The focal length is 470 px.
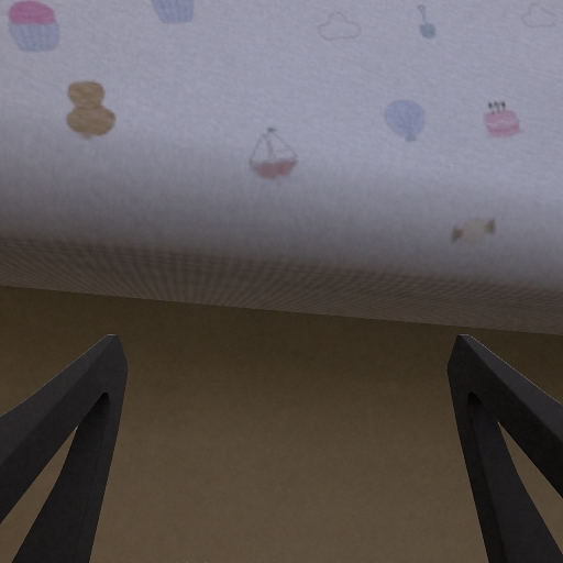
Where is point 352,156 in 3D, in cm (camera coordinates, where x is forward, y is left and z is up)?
(23.9, -3.6, 6.4)

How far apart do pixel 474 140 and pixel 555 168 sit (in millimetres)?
51

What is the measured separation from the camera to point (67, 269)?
296 millimetres

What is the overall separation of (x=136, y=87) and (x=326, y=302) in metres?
0.214

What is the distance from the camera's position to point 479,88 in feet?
0.861

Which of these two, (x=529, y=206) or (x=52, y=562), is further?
(x=529, y=206)

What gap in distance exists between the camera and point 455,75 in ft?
0.855

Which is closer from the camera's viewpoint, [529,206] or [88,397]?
[88,397]

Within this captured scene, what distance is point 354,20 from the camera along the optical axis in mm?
254

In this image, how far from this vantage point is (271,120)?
233mm

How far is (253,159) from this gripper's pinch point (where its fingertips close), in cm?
12.7

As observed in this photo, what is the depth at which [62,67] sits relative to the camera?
213mm

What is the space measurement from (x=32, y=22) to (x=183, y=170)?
9.3 centimetres

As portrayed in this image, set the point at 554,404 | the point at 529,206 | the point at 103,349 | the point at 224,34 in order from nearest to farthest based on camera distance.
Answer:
the point at 554,404 → the point at 103,349 → the point at 224,34 → the point at 529,206

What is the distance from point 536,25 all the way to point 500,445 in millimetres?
271

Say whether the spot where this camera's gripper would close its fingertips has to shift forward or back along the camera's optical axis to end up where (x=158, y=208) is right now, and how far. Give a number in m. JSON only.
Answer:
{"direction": "forward", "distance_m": 0.097}

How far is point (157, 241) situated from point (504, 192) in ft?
0.611

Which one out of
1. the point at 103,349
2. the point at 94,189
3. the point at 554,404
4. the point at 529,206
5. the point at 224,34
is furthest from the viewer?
the point at 529,206

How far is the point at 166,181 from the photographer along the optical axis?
0.221m

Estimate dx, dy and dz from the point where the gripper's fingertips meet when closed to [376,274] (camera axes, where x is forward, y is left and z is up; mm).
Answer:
(141, -53, 23)

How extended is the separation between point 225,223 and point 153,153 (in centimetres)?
4.7

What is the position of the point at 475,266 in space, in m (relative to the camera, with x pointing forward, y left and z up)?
(0.267, -0.110, 0.008)

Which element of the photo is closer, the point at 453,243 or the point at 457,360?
the point at 457,360

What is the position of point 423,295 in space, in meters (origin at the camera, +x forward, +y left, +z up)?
(0.307, -0.093, -0.009)

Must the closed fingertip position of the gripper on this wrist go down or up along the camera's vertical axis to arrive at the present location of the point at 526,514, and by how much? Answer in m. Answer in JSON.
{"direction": "down", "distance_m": 0.033}

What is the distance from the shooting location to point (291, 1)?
248 millimetres

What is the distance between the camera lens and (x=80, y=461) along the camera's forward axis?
4.36 inches
